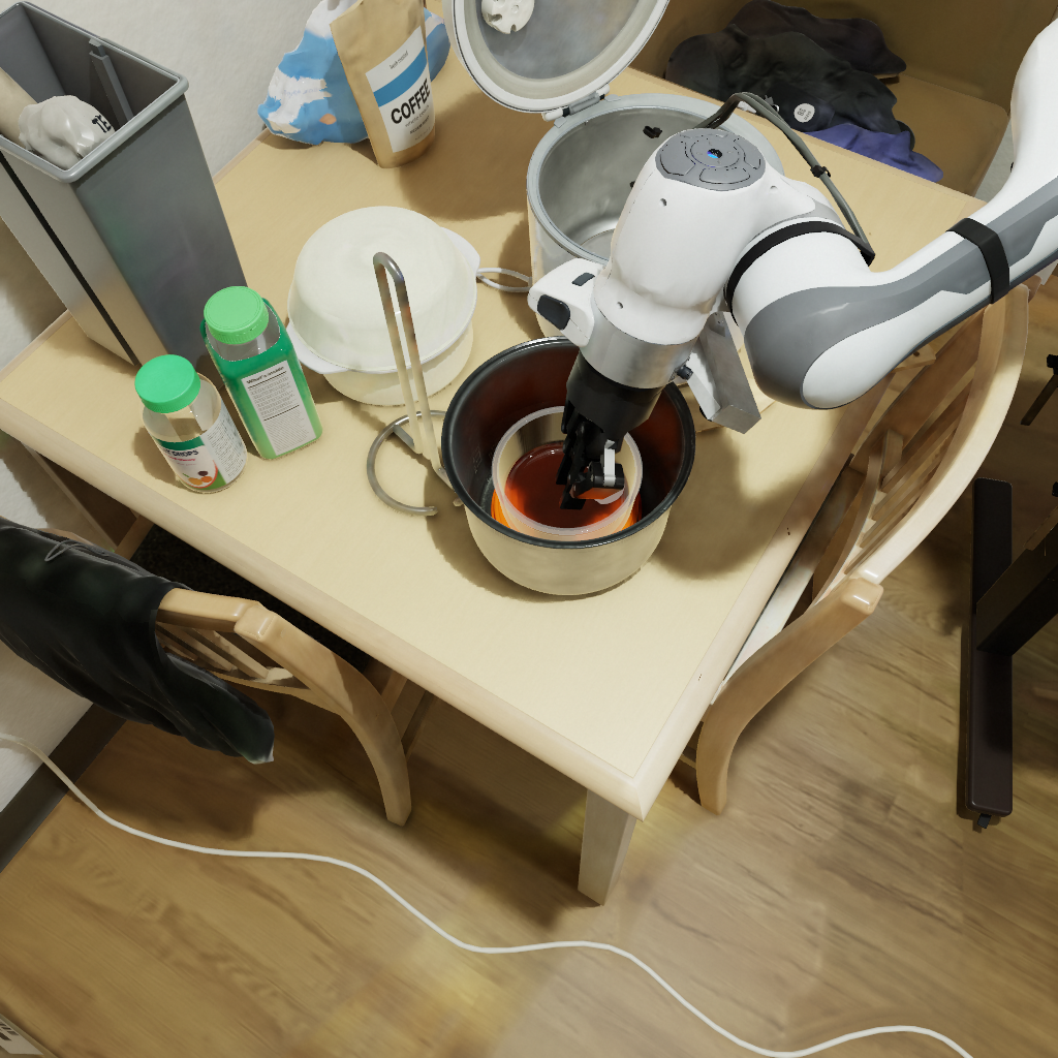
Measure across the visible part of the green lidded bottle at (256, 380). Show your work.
True span ≈ 7.6 cm
Opposite edges: (229, 394), (298, 361)
Span in the image = sqrt((298 - 229)^2 + (394 - 361)^2) = 76 px
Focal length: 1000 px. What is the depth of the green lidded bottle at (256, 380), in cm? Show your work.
Depth = focal length * true span / span in the image = 1000 * 7.6 / 76 = 100.0 cm
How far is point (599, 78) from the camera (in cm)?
105.0
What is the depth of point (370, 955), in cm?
158.4
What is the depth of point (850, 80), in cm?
170.7
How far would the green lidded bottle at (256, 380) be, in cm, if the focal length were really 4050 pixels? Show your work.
Depth = focal length * true span / span in the image = 4050 * 7.6 / 76 = 405.0 cm
